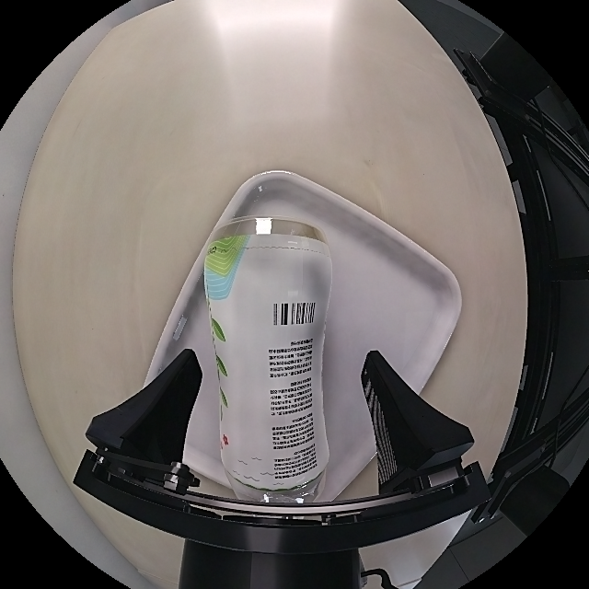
**Question:** which is deeper the spot at [193, 337] or the bottle at pixel [261, 306]
**Answer:** the spot at [193, 337]

**Question:** How far is the bottle at pixel [261, 306] away from the spot at [193, 337] in centimetres?
**Answer:** roughly 9.6 cm

**Question:** What is the distance between the camera and the spot at [332, 92] in centimetres?
**Answer:** roughly 16.2 cm

**Question:** Is the spot at [187, 151] less than 7 cm out from the lens? Reply YES or NO.
**Answer:** NO

